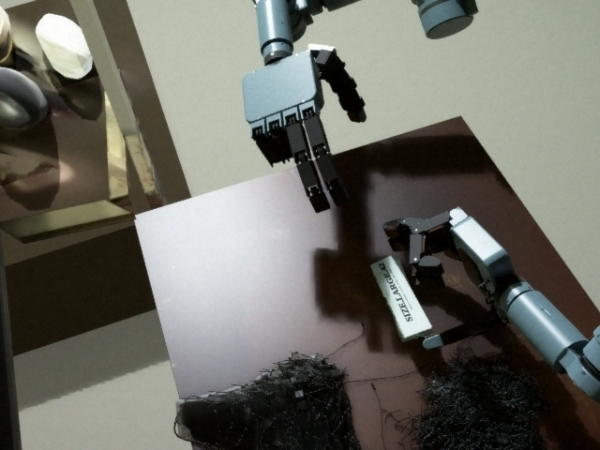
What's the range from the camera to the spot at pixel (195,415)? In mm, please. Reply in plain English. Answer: 1022 mm.
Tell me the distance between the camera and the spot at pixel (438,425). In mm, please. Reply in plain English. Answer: 963 mm from the camera.
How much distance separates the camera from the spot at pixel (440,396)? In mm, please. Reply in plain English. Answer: Roughly 992 mm from the viewpoint.
